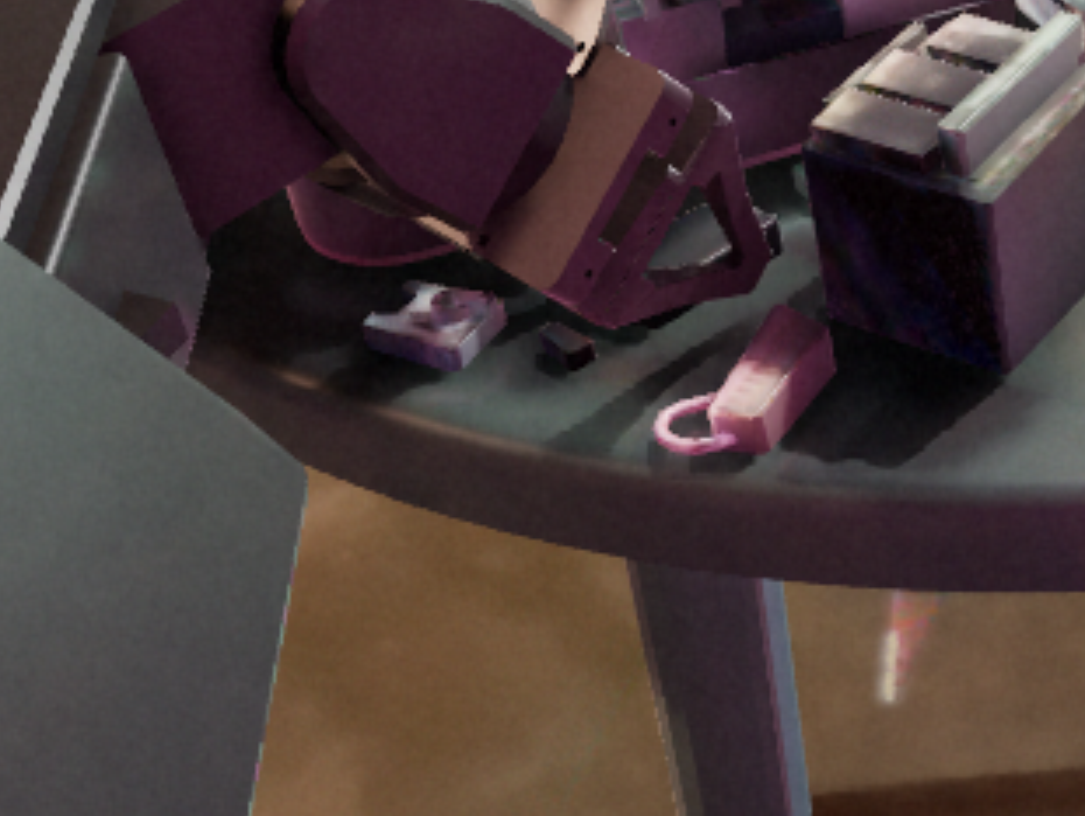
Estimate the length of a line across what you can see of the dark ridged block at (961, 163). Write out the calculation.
True span: about 10.3 cm
Endpoints: (952, 21), (974, 364)
Span in the image = sqrt((974 - 952)^2 + (364 - 21)^2) = 344 px
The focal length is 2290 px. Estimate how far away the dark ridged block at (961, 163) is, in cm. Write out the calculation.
Depth = focal length * true span / span in the image = 2290 * 10.3 / 344 = 68.6 cm
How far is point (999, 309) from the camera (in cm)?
63.3
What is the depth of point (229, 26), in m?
0.52
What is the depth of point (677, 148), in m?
0.62
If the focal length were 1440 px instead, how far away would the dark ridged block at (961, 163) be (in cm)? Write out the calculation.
Depth = focal length * true span / span in the image = 1440 * 10.3 / 344 = 43.1 cm
